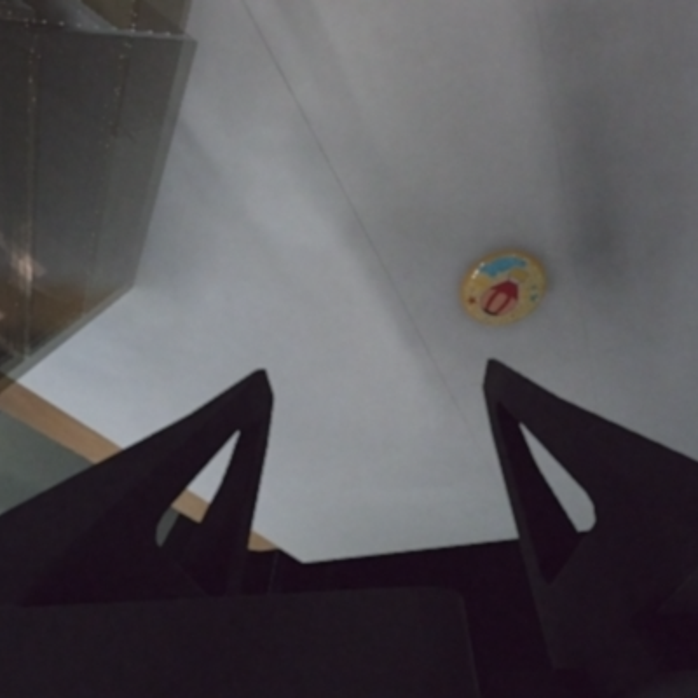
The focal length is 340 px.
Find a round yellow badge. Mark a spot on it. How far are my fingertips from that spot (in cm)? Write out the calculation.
Where the fingertips would meet: at (377, 378), depth ≈ 12.0 cm
Round yellow badge: at (491, 283), depth ≈ 17.6 cm
Forward = object depth - fingertip depth = 17.6 - 12.0 = 5.6 cm
Right of the fingertips ≈ 5.6 cm
Down from the fingertips ≈ -4.3 cm
Total distance = sqrt(forward^2 + right^2 + down^2) = sqrt(5.6^2 + 5.6^2 + (-4.3)^2) = 9.0 cm
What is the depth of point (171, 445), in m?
0.069
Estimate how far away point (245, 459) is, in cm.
10.2
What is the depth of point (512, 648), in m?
0.905
